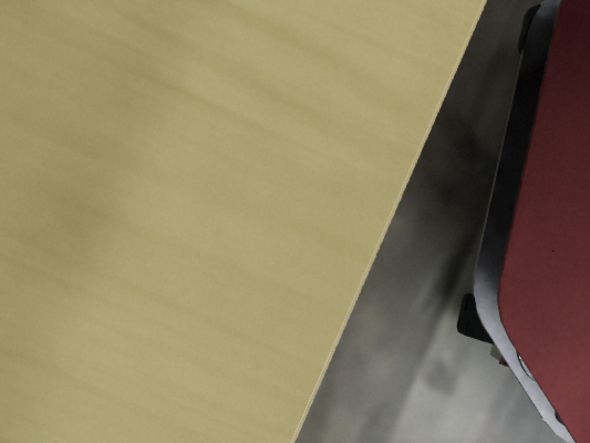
camera range to pixel (185, 313) (centimeters): 25
deeper object, pixel (505, 40) vs pixel (31, 295): pixel (505, 40)
range to pixel (454, 17) (centimeters): 25
pixel (495, 165)/pixel (260, 382) farther from lens: pixel (495, 165)
